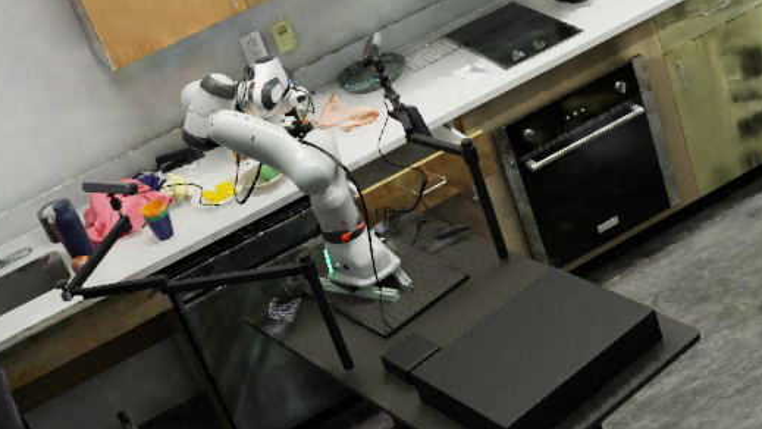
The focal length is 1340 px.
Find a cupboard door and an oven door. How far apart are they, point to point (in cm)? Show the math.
Cupboard door: pixel (737, 124), depth: about 473.7 cm
Oven door: pixel (570, 206), depth: about 452.7 cm
Gap in the image plane: about 68.4 cm
Depth gap = 473.7 - 452.7 = 21.0 cm
Straight-line distance = sqrt(gap in the image plane^2 + depth gap^2) = sqrt(68.4^2 + 21.0^2) = 71.6 cm
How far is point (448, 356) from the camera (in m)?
3.205
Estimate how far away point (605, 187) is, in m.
4.560
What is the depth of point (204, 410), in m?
4.819
